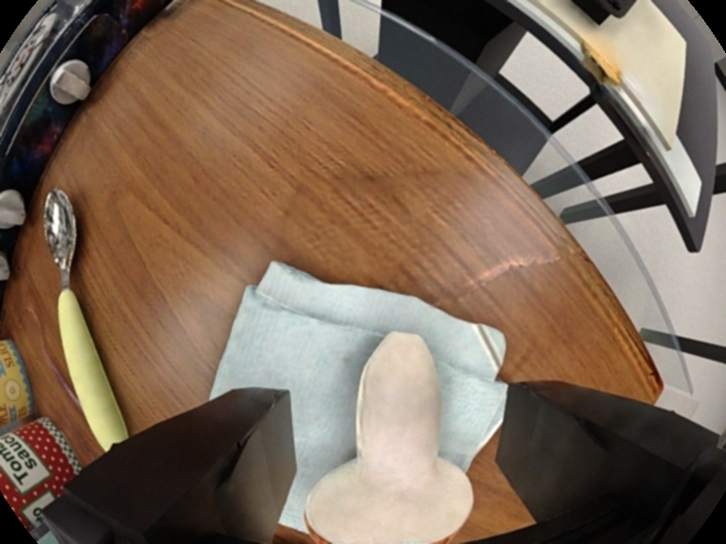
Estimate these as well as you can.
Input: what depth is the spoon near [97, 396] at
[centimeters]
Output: 9.2 cm.
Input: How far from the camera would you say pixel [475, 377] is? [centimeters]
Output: Looks like 9.7 cm.
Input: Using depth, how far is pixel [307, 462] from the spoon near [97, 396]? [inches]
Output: Straight line: 4.3 in.
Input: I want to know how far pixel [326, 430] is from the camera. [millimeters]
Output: About 96 mm from the camera.
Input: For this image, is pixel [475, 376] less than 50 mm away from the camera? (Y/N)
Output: N
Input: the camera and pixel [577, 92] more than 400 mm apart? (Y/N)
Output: Y
